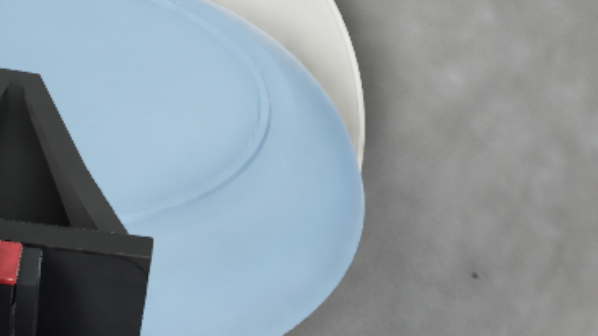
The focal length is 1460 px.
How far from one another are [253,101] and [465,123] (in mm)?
123

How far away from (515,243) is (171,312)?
0.19m

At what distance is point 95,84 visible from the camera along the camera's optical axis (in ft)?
1.39

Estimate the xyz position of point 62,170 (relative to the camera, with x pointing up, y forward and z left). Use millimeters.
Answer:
(0, 272, 44)

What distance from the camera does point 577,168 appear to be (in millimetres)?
531

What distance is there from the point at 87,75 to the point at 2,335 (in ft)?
0.66

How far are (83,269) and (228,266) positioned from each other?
145 mm

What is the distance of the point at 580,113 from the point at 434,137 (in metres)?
0.06

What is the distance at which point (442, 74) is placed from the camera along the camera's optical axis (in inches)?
20.99

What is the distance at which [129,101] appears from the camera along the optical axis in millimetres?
419

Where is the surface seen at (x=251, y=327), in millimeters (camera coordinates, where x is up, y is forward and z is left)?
(-41, 380, 12)

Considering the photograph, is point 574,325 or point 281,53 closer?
point 281,53

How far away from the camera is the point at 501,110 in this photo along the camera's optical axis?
0.53 m

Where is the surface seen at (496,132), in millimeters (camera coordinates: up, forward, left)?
(13, 530, -71)

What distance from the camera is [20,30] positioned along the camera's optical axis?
0.44 m

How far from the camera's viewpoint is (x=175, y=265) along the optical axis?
0.37 m

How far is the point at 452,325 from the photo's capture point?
1.661 ft

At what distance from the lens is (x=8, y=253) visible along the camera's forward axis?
22.6 centimetres

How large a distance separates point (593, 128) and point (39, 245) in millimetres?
342
